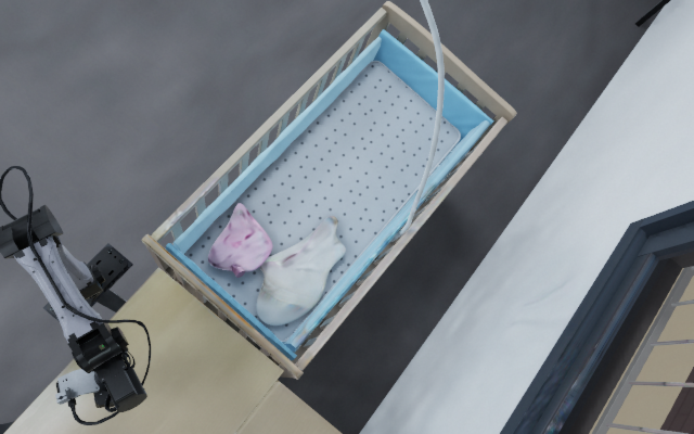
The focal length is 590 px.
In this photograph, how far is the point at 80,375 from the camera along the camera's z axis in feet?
3.796

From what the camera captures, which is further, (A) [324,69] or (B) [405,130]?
(B) [405,130]

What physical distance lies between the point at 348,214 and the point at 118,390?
0.942 metres

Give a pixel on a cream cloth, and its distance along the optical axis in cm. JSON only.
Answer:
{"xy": [301, 269], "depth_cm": 171.7}

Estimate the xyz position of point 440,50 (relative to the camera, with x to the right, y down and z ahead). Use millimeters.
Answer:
(172, -306, 1074)

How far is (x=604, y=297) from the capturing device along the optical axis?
1.316m

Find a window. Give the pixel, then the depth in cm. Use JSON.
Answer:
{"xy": [528, 410], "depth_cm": 121.6}

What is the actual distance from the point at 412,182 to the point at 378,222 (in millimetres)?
182

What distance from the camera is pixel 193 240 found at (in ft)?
5.532

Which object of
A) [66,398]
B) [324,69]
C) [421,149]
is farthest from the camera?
[421,149]

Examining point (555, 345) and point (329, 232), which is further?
point (329, 232)

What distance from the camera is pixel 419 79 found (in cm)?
192.6

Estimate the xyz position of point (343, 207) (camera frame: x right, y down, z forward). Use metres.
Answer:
(-0.012, -0.029, 1.837)

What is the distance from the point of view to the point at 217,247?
1689mm

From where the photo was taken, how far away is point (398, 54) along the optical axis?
190.4cm

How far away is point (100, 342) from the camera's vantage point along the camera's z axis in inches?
40.74

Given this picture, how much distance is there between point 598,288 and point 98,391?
43.11 inches

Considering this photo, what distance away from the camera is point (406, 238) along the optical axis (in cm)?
166.2

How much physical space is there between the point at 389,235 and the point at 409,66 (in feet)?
1.945

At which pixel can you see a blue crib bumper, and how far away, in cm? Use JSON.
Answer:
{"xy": [421, 78], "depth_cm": 191.4}

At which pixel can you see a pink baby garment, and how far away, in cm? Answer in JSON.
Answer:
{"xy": [243, 237], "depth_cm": 170.5}
